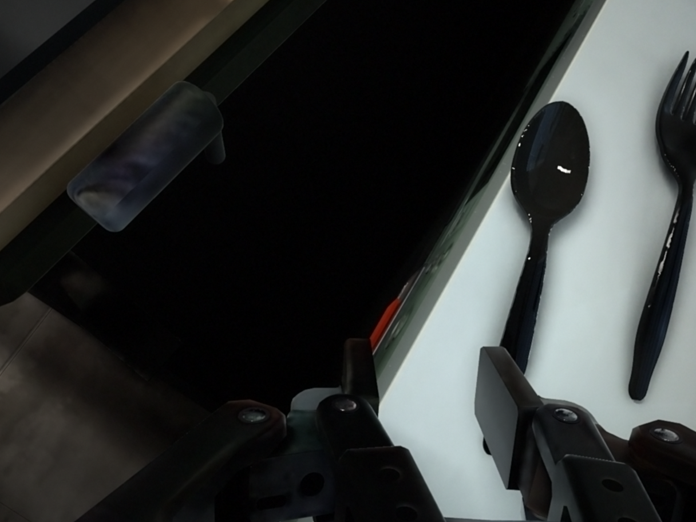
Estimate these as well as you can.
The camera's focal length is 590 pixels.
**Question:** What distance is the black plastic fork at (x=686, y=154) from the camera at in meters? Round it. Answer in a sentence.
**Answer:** The black plastic fork at (x=686, y=154) lies at roughly 0.24 meters from the camera.

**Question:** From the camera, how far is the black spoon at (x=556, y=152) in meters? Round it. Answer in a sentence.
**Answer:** From the look of it, the black spoon at (x=556, y=152) is 0.24 meters from the camera.

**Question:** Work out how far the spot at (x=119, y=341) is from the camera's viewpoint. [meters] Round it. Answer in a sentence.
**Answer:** The range from the camera to the spot at (x=119, y=341) is 0.89 meters.

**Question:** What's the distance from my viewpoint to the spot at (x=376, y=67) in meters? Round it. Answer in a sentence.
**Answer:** The spot at (x=376, y=67) appears at a camera distance of 1.22 meters.

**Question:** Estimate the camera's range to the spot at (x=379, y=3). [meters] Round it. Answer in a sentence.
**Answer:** The photo places the spot at (x=379, y=3) at a depth of 1.26 meters.

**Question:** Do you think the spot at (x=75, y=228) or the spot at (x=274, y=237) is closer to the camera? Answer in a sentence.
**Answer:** Between the spot at (x=75, y=228) and the spot at (x=274, y=237), the one more in the foreground is the spot at (x=75, y=228).

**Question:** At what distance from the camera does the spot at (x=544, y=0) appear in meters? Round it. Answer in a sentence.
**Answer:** In this image, the depth of the spot at (x=544, y=0) is roughly 1.32 meters.

